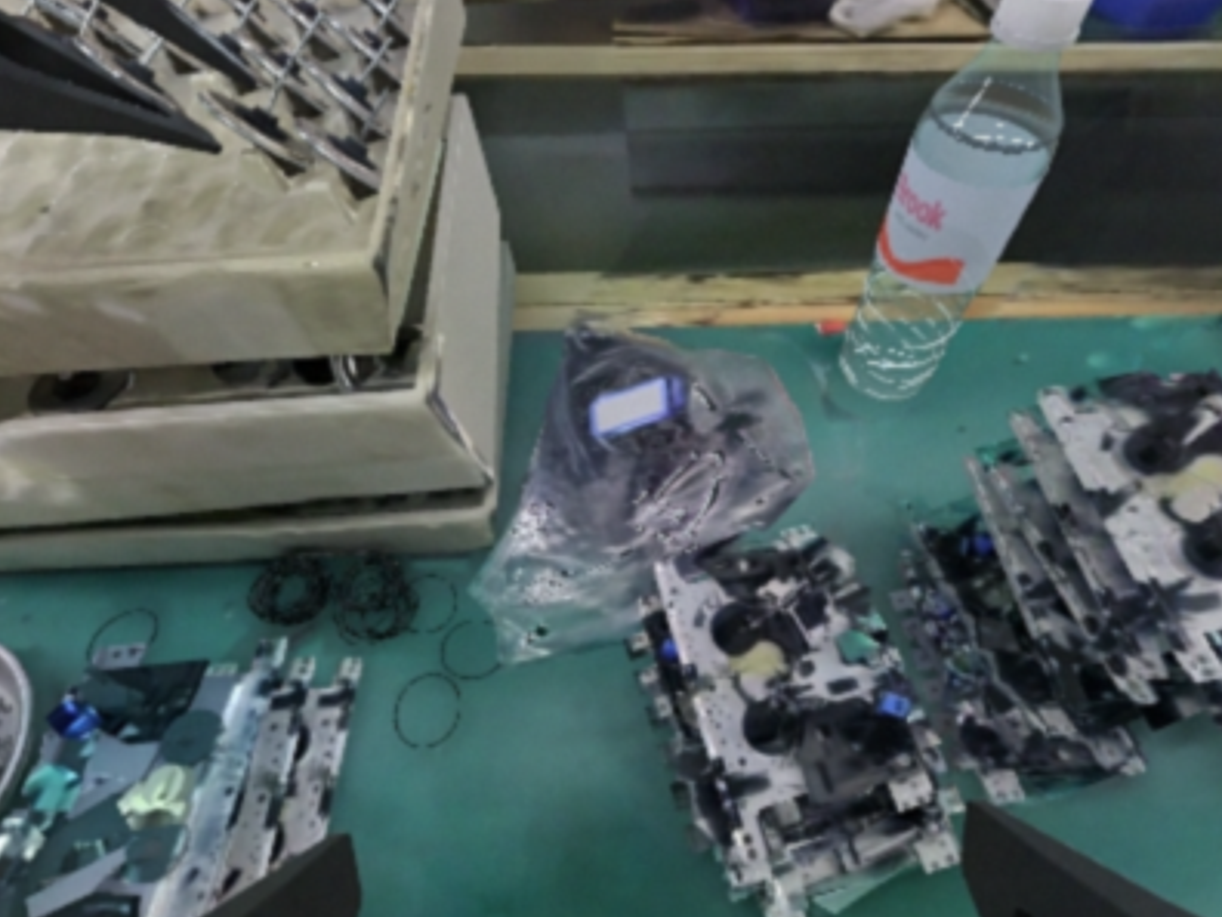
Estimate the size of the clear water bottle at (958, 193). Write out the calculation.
True size: about 18.9 cm
Endpoints: (860, 391), (1030, 51)
Size in pixels = sqrt((1030 - 860)^2 + (391 - 51)^2) = 380 px
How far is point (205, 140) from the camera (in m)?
0.216
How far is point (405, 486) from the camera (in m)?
0.295
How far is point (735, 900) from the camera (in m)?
0.256
